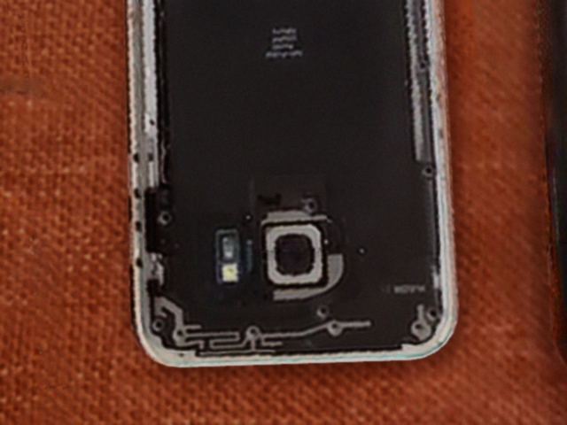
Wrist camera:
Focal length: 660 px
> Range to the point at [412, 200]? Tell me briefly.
Looking through the camera, the point at [412, 200] is about 14.4 centimeters away.
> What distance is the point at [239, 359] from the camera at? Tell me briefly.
The z-distance from the camera to the point at [239, 359] is 14.1 centimeters.
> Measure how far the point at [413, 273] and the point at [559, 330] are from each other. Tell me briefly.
From the point at [413, 273] to the point at [559, 330] it is 3.5 centimeters.
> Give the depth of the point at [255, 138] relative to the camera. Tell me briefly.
In camera coordinates, the point at [255, 138] has a depth of 14.5 centimeters.
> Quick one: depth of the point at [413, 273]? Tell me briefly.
The estimated depth of the point at [413, 273] from the camera is 14.3 centimeters.
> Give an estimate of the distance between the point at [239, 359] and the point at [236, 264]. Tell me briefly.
The estimated distance from the point at [236, 264] to the point at [239, 359] is 2.0 centimeters.
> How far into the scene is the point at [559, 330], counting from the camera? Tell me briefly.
Seen from the camera, the point at [559, 330] lies at a depth of 14.4 centimeters.
